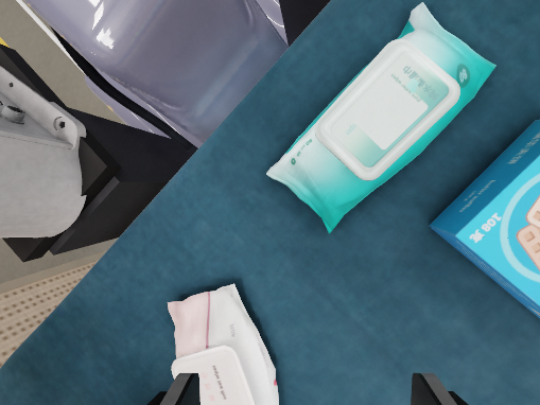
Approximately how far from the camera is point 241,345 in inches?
9.04

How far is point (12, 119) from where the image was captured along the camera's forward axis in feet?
0.809

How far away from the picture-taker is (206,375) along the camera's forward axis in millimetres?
218

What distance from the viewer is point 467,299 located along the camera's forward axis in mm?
205

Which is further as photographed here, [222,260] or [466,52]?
[222,260]

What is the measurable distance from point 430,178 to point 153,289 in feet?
1.131

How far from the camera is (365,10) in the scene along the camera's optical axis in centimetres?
20.3

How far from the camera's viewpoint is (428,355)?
219mm

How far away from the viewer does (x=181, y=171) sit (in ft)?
0.873

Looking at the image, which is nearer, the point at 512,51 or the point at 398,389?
the point at 512,51

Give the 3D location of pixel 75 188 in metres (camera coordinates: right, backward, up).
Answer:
(-0.216, -0.274, 0.017)

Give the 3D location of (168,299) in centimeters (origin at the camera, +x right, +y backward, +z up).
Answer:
(-12.0, -28.6, -11.9)

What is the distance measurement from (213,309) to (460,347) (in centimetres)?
26.6

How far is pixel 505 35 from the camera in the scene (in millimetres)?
176

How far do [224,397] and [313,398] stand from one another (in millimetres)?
111

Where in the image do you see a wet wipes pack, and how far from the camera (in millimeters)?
(343, 136), 169 millimeters

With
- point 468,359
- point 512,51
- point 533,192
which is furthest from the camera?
point 468,359

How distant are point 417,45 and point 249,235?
24.1cm
